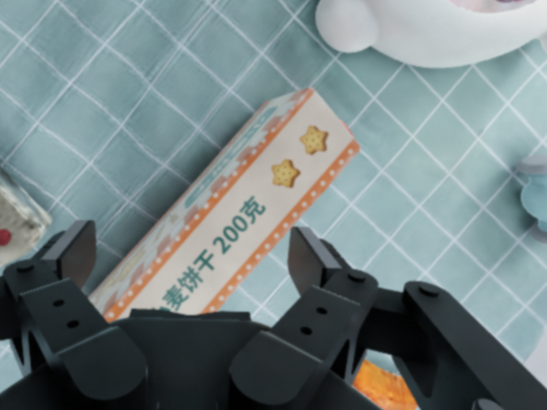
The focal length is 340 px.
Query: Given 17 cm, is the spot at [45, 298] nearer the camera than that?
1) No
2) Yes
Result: 2
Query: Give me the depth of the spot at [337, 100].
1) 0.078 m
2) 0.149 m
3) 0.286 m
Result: 3
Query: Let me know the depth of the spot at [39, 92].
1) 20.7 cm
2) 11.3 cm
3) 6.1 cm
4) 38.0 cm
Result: 1
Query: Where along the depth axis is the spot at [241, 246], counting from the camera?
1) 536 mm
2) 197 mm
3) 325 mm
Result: 2
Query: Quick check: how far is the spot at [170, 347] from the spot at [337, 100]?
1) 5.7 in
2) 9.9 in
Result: 2
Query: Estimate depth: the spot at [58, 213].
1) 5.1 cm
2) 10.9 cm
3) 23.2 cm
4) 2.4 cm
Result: 3
